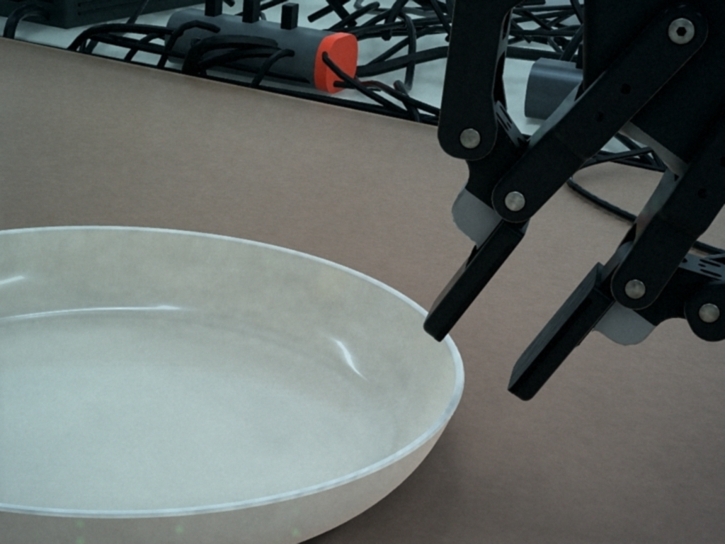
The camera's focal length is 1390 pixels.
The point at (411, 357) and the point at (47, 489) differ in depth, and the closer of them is the point at (47, 489).
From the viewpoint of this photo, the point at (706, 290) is 34.1 cm away.
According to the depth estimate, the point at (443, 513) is 38.1 cm from the camera.
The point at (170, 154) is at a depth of 69.3 cm.
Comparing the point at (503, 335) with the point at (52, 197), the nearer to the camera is the point at (503, 335).
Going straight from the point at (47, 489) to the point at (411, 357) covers 12.4 cm.
